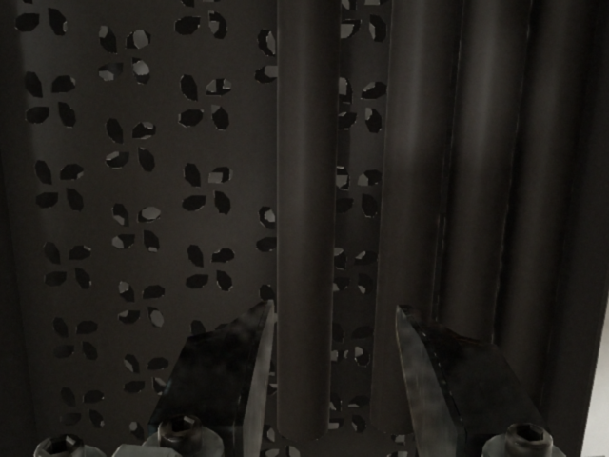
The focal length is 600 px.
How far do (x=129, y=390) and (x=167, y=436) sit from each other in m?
0.215

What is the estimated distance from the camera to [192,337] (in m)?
0.103

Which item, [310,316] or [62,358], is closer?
[310,316]

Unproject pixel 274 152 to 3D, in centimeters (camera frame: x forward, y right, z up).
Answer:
(19.9, -1.0, 2.5)

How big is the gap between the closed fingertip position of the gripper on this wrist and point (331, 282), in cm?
6.0

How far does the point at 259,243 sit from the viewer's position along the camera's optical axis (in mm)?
249

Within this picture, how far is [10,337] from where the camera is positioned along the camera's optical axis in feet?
0.692

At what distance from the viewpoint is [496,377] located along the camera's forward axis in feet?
0.302

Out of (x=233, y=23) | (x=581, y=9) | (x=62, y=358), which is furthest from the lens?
(x=62, y=358)

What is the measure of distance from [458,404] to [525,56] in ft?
0.429

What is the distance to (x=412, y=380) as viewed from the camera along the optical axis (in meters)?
0.114

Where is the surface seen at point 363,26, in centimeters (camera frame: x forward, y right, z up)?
(18.7, 1.8, 6.3)

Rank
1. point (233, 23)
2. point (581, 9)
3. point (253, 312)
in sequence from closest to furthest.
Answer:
point (253, 312) < point (581, 9) < point (233, 23)

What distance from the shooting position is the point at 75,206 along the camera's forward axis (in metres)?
0.245

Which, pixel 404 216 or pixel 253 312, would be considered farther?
pixel 404 216

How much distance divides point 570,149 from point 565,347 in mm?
65

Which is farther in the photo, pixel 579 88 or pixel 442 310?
pixel 442 310

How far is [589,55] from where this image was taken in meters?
0.173

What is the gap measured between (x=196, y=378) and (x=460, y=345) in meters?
0.044

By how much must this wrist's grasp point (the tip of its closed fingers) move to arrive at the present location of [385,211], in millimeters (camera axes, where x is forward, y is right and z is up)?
(52, 19, 25)

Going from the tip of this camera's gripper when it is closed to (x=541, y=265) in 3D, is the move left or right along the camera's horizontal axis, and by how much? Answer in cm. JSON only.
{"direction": "right", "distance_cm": 6.8}

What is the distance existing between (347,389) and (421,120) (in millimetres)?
105

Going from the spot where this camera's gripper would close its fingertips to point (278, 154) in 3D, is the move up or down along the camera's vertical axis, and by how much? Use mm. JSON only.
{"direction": "up", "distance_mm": 43}

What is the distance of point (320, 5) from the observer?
168 mm

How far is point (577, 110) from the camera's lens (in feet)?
0.578

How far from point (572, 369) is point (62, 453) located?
16.9 cm

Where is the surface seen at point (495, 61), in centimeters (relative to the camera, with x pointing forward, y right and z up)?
(17.2, 5.4, 4.8)
